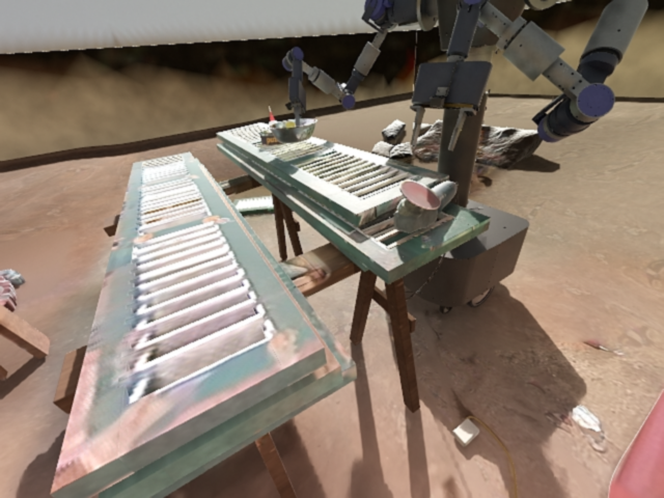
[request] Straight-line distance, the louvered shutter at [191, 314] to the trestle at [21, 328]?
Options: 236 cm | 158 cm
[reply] 158 cm
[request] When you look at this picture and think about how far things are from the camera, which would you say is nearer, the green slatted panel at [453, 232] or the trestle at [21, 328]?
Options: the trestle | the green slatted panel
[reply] the green slatted panel
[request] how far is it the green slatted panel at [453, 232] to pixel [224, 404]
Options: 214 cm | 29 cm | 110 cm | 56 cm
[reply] 56 cm
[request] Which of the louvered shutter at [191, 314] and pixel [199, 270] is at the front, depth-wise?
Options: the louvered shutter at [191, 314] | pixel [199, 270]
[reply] the louvered shutter at [191, 314]
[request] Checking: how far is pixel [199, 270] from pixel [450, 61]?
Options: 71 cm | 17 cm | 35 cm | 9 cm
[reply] 71 cm
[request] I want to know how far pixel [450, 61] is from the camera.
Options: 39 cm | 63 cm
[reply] 63 cm
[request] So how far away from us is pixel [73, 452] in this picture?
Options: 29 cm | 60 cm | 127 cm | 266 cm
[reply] 29 cm
